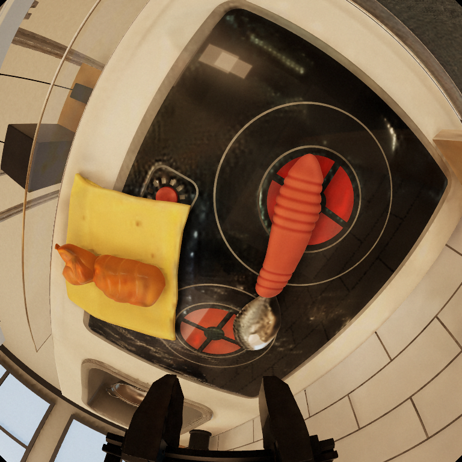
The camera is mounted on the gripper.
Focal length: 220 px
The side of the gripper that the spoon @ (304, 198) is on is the right.
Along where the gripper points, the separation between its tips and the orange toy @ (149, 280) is 35 mm.
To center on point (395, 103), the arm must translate right.
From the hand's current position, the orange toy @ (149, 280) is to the left.
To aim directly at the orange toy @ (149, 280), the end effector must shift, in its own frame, up.
